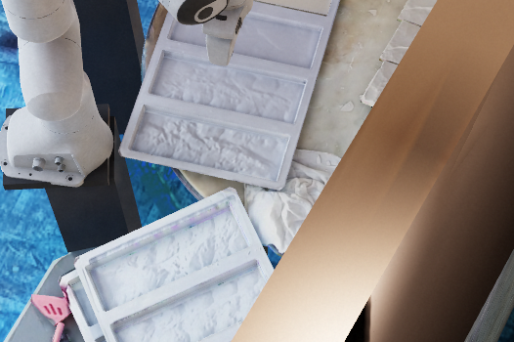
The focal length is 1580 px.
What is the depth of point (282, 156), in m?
3.07
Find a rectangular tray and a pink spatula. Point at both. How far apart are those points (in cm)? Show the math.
Rectangular tray: pixel (186, 94), depth ≈ 314.2 cm
Pink spatula: pixel (53, 310), depth ≈ 302.1 cm
Gap across the image ≈ 49.0 cm
Depth gap = 314.2 - 302.1 = 12.1 cm
Total distance = √(gap across the image² + depth gap²) = √(49.0² + 12.1²) = 50.5 cm
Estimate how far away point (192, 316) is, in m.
2.96
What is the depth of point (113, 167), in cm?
309.0
